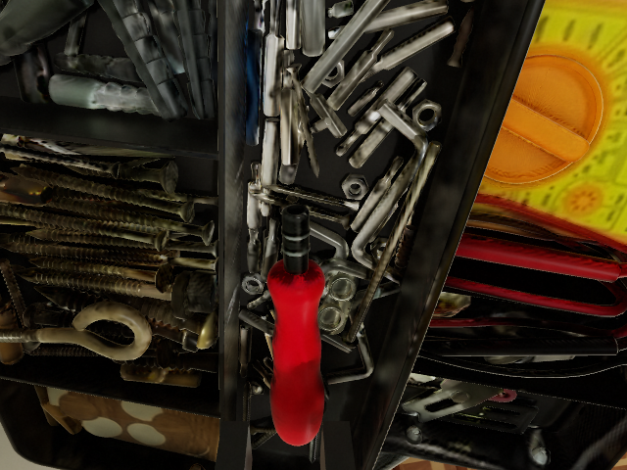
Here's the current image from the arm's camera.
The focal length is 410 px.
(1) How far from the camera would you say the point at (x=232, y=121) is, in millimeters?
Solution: roughly 98 millimeters
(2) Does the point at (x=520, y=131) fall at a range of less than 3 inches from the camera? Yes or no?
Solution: no
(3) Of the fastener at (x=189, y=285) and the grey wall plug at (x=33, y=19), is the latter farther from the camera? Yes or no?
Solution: no
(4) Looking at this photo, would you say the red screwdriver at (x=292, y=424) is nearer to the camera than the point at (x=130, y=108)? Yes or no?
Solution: no
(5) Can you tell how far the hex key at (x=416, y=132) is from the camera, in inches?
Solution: roughly 4.1 inches
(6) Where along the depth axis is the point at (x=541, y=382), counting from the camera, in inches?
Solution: roughly 7.1 inches
